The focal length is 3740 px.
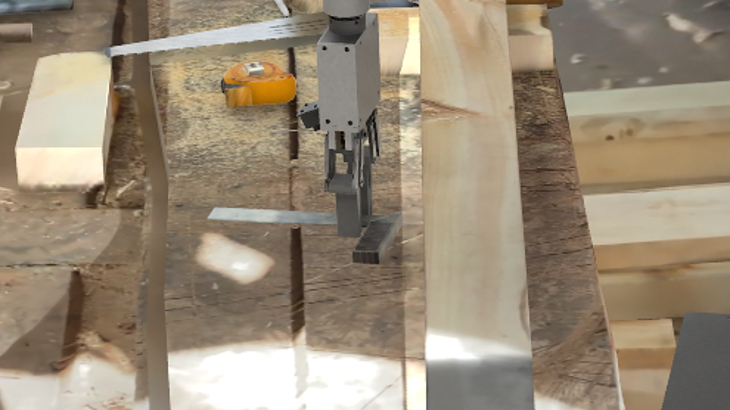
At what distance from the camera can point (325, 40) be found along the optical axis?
369.3 cm

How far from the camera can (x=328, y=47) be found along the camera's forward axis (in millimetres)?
3685

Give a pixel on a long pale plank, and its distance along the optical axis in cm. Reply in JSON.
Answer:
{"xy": [462, 84], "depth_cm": 403.0}

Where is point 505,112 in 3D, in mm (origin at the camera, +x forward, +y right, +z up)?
(3963, 148, 98)

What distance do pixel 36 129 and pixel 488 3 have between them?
0.532m

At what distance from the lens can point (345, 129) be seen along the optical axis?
3717 millimetres

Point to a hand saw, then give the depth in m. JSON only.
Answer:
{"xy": [276, 28], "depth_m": 4.383}

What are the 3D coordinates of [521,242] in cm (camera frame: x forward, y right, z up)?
(369.2, 15.4, -3.7)

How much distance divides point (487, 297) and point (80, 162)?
2.194 ft

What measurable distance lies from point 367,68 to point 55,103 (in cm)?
57.9

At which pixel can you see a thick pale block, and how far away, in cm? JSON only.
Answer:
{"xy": [53, 160], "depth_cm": 408.6}

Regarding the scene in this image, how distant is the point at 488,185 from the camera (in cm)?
380.9

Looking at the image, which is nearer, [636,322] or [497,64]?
[497,64]

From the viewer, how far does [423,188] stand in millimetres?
3807

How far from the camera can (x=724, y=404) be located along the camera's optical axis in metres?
4.610

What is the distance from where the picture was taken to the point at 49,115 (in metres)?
4.162

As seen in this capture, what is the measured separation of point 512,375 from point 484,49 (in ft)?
2.421

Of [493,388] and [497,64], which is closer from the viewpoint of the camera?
[493,388]

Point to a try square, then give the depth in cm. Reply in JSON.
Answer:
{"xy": [375, 252], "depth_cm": 372.2}

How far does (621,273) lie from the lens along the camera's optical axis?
5.759 metres

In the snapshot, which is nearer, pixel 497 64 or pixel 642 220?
pixel 497 64

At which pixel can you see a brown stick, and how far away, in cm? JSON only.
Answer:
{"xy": [14, 33], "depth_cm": 449.9}
